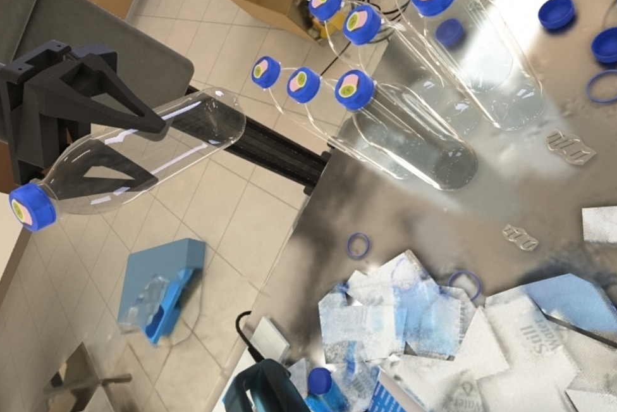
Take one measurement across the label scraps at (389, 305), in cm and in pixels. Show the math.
Actual size ≈ 17.8 cm
Edges: (319, 308), (472, 302)
Size in pixels = sqrt((472 - 319)^2 + (308 - 302)^2) = 153 px
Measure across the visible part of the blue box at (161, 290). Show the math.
Actual size ≈ 50.5 cm
Edges: (153, 343), (170, 242)
Size in pixels = sqrt((170 - 153)^2 + (343 - 242)^2) = 102 px
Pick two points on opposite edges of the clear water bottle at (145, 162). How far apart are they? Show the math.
Actual size ≈ 4.8 cm
Edges: (126, 129), (159, 186)
Size in pixels = sqrt((159 - 126)^2 + (186 - 129)^2) = 66 px
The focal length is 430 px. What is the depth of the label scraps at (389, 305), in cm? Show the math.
Depth = focal length * actual size / size in pixels = 430 * 17.8 / 153 = 50.0 cm
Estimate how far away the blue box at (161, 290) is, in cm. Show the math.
Depth = focal length * actual size / size in pixels = 430 * 50.5 / 102 = 212.9 cm
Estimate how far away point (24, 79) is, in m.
0.281
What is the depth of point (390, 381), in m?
0.440
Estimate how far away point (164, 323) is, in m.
2.074
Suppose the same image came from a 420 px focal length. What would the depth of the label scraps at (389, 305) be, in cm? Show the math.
Depth = focal length * actual size / size in pixels = 420 * 17.8 / 153 = 48.9 cm
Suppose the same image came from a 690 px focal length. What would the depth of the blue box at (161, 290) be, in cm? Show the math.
Depth = focal length * actual size / size in pixels = 690 * 50.5 / 102 = 341.6 cm
